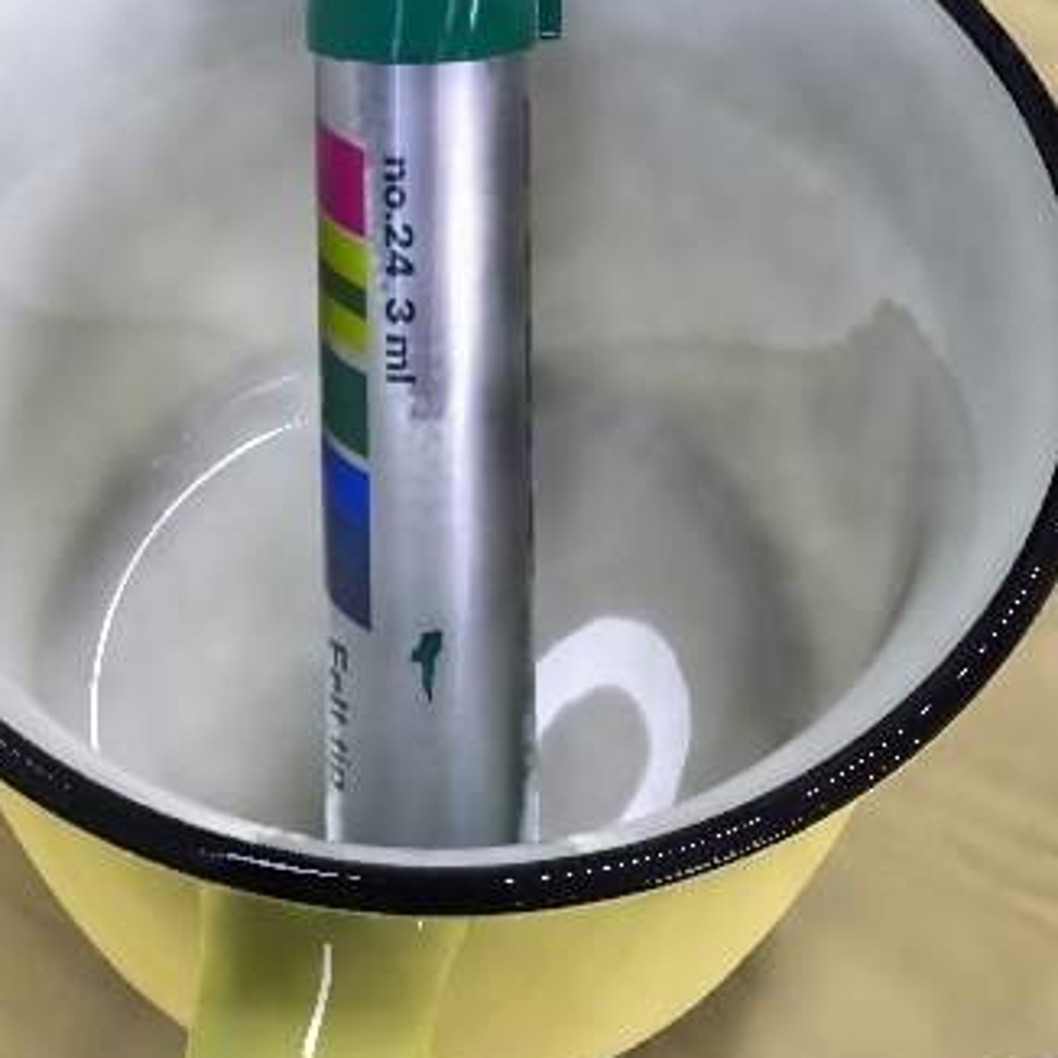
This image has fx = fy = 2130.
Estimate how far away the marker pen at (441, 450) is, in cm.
18.0
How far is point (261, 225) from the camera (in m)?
0.211
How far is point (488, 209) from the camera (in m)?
0.167
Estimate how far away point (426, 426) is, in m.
0.172
